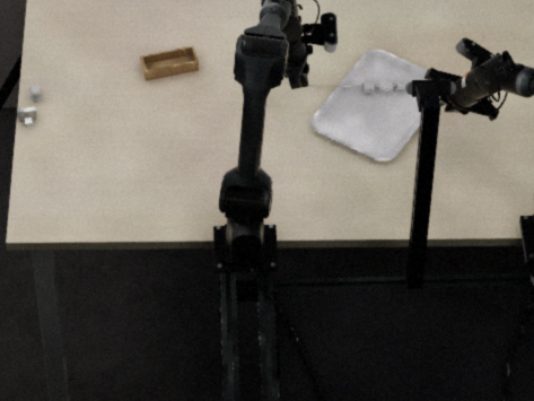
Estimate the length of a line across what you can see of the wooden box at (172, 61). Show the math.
Actual span ~ 12.1 cm
Edges: (142, 68), (197, 57)
Span in the image = sqrt((197 - 142)**2 + (68 - 57)**2) = 56 px
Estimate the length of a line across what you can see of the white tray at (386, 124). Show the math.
Actual span ~ 20.0 cm
Edges: (328, 96), (411, 136)
Span in the image = sqrt((411 - 328)**2 + (136 - 96)**2) = 92 px
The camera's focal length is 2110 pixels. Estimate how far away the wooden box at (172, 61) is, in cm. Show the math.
Depth = focal length * actual span / span in the image = 2110 * 12.1 / 56 = 455.9 cm
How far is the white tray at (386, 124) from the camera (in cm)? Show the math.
Depth = focal length * actual span / span in the image = 2110 * 20.0 / 92 = 458.7 cm
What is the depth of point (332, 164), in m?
4.322
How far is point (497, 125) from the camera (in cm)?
439.6
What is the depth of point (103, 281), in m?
5.031
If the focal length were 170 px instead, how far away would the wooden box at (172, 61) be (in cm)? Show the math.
Depth = focal length * actual span / span in the image = 170 * 12.1 / 56 = 36.7 cm
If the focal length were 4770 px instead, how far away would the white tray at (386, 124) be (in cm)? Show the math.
Depth = focal length * actual span / span in the image = 4770 * 20.0 / 92 = 1037.0 cm
